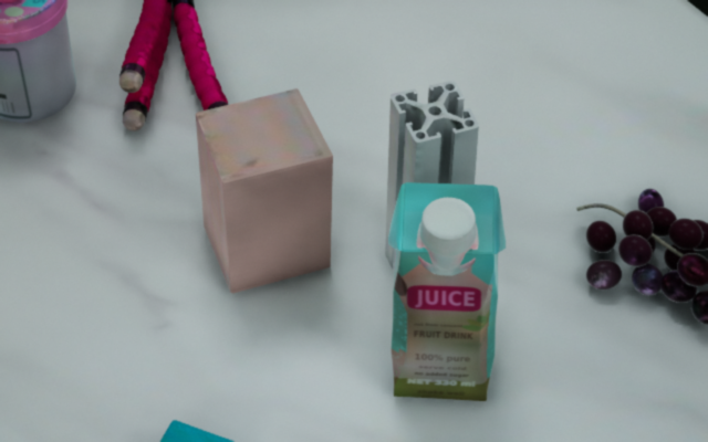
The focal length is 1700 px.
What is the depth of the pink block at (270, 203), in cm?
105.9
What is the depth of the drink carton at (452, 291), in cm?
90.7
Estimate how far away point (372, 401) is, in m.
0.967
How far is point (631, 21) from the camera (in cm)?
117.9
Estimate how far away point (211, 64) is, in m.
1.152
